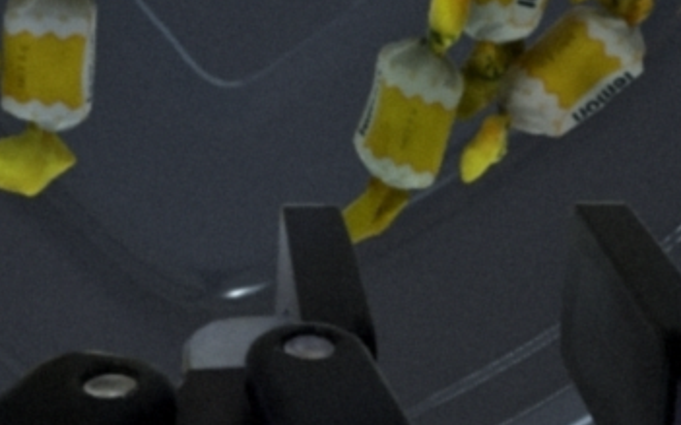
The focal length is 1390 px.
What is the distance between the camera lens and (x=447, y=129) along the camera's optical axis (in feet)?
0.781

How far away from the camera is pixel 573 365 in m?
0.172

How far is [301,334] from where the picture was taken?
128mm

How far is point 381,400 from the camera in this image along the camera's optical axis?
0.116 metres

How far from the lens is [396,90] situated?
0.769 ft

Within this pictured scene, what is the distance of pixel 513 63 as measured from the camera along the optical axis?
0.244 meters

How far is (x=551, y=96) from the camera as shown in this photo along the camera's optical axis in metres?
0.239

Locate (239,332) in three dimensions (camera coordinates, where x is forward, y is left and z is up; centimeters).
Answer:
(14.1, 1.0, -1.2)

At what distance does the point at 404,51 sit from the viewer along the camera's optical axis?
235 mm

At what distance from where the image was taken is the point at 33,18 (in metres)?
0.223

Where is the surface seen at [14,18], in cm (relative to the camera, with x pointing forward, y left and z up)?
(22.3, 5.3, 3.2)
